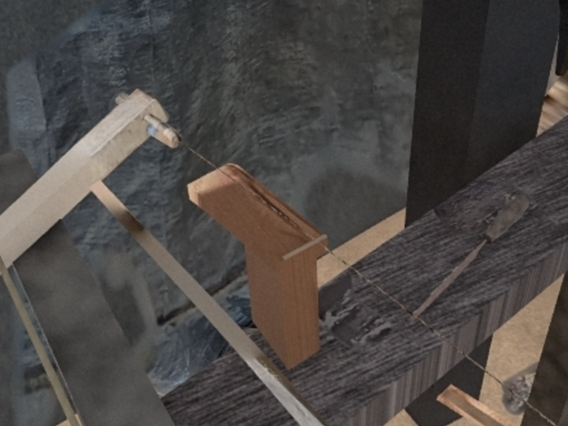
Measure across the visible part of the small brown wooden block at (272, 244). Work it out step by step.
Physical size ≈ 19.7 cm
Edge pixels: (230, 163), (319, 335)
Size in the image = sqrt((319 - 230)^2 + (335 - 163)^2) = 194 px
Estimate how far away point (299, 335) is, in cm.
76.0
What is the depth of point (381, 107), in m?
1.626
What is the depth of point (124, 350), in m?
0.640
